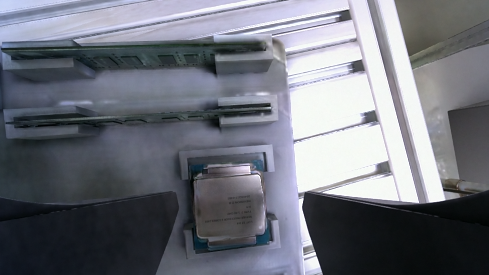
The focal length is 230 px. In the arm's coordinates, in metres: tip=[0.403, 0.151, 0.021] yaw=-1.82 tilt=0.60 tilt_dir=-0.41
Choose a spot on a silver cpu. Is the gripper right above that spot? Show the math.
Silver cpu: pixel (215, 204)
Where the gripper would land: (237, 190)
Error right in the picture ≈ -0.013 m
Error up in the picture ≈ -0.007 m
Picture right, in the arm's axes = (cos(yaw), sin(yaw)) = (cos(-1.82), sin(-1.82)) = (-0.247, -0.969)
Picture up, in the arm's axes = (-sin(yaw), cos(yaw)) = (0.969, -0.247)
Move = error right · picture right + error up · picture up = -0.013 · (-0.247, -0.969) + (-0.007) · (0.969, -0.247) = (-0.004, 0.014) m
New position = tip + move = (0.403, 0.151) + (-0.004, 0.014) = (0.399, 0.165) m
Distance to move = √((-0.004)² + 0.014²) = 0.015 m
Lined up (within 0.02 m)? 0.015 < 0.02, so yes
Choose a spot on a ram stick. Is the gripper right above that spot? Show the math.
Ram stick: pixel (135, 119)
Where the gripper would land: (237, 190)
Error right in the picture ≈ -0.057 m
Error up in the picture ≈ 0.041 m
Picture right, in the arm's axes = (cos(yaw), sin(yaw)) = (cos(-1.82), sin(-1.82)) = (-0.247, -0.969)
Picture up, in the arm's axes = (-sin(yaw), cos(yaw)) = (0.969, -0.247)
Move = error right · picture right + error up · picture up = -0.057 · (-0.247, -0.969) + 0.041 · (0.969, -0.247) = (0.054, 0.045) m
New position = tip + move = (0.403, 0.151) + (0.054, 0.045) = (0.457, 0.196) m
Distance to move = √(0.054² + 0.045²) = 0.070 m
Lined up (within 0.02 m)? 0.070 ≥ 0.02, so no
